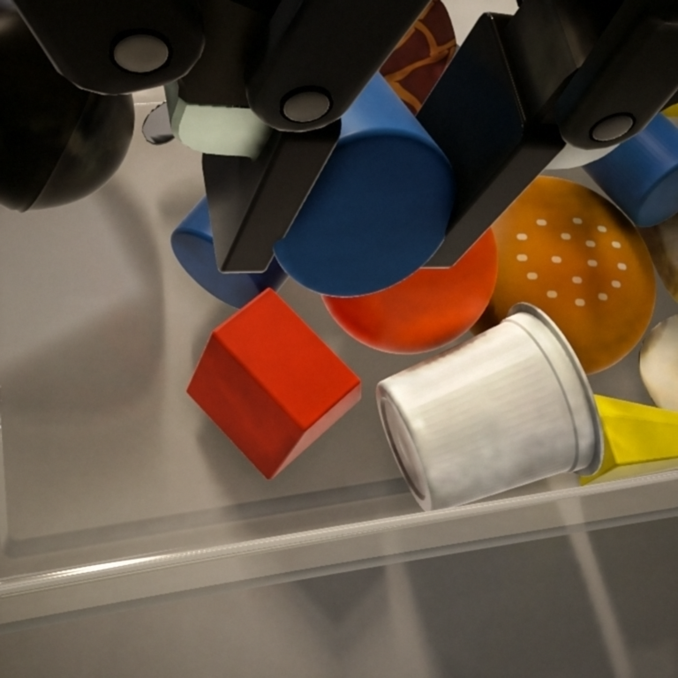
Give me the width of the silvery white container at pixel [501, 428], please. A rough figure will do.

Roughly 4 cm

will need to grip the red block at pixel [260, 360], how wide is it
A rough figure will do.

Roughly 4 cm

